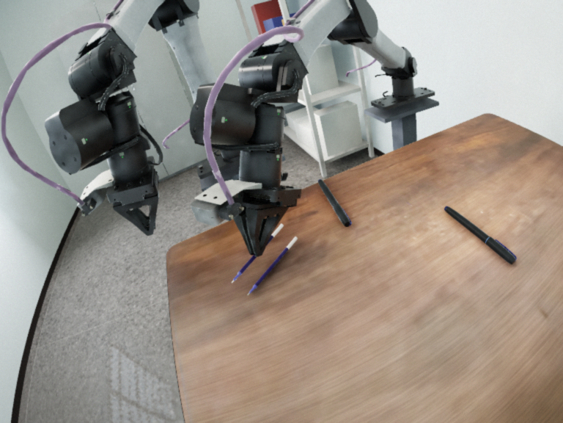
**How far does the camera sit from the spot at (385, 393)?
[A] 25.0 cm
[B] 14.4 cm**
[A]

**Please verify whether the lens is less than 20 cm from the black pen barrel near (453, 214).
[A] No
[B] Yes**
[A]

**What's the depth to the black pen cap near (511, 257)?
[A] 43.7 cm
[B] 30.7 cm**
[B]

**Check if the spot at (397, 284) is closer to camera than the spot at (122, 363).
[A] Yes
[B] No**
[A]

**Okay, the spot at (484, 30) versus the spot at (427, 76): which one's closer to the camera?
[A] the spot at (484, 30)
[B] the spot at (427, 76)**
[A]

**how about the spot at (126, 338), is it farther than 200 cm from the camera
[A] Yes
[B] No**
[B]

